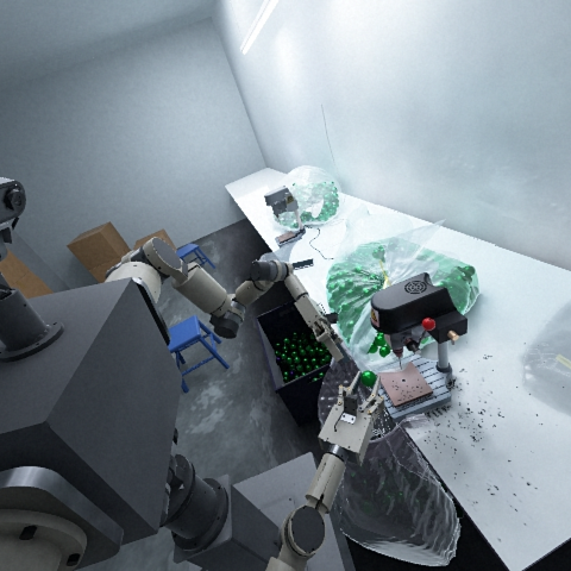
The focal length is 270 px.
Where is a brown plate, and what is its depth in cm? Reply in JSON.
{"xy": [405, 380], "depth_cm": 77.3}
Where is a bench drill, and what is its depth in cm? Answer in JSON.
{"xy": [280, 204], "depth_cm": 175.1}
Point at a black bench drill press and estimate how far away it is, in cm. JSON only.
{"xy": [425, 313], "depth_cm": 59.0}
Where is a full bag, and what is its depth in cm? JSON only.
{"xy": [319, 188], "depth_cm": 193.5}
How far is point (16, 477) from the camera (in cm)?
22.4
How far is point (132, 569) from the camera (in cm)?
122.2
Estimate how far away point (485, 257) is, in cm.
112.0
